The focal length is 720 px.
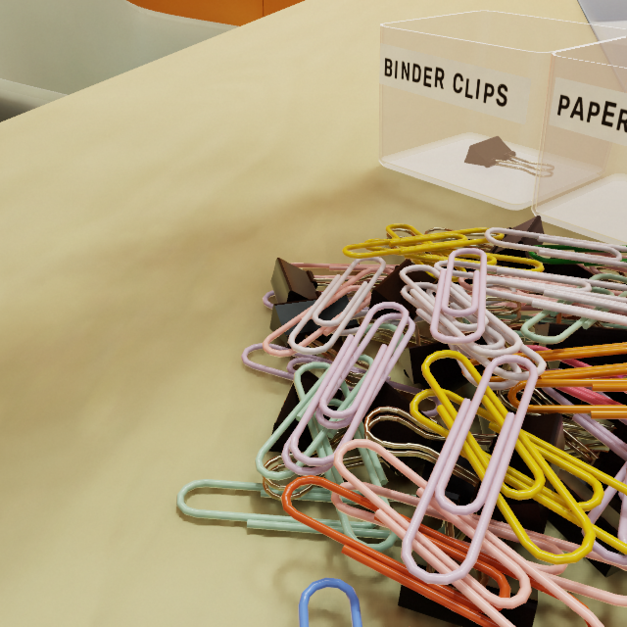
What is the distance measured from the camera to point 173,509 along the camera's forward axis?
0.432 feet

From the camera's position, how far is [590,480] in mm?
112

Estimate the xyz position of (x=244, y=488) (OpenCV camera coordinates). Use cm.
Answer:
(-1.3, 3.3, 13.5)

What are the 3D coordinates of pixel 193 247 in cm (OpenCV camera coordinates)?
(-3.8, -2.1, 23.0)

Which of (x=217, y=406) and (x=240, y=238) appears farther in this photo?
(x=240, y=238)

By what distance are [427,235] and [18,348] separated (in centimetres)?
11.2

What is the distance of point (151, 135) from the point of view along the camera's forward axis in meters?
0.334

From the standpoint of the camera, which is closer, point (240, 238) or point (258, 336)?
point (258, 336)

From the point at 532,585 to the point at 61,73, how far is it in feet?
4.021

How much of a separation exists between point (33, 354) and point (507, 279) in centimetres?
11.5

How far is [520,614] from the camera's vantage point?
4.21 inches

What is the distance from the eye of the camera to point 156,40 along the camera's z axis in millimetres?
1268

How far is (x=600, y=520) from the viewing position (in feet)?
0.395

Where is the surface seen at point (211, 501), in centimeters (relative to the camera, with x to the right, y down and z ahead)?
(-1.9, 3.5, 13.4)

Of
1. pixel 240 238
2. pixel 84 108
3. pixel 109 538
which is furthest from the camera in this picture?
pixel 84 108

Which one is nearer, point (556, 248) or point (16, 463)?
point (16, 463)

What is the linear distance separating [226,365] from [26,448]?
48 millimetres

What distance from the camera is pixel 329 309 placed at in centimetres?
18.3

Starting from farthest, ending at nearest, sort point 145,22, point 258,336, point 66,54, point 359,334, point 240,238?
1. point 145,22
2. point 66,54
3. point 240,238
4. point 258,336
5. point 359,334

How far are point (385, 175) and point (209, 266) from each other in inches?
4.07

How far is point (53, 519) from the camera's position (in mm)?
129

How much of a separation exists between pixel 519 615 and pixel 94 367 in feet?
0.357

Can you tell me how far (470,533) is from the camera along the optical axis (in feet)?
0.348
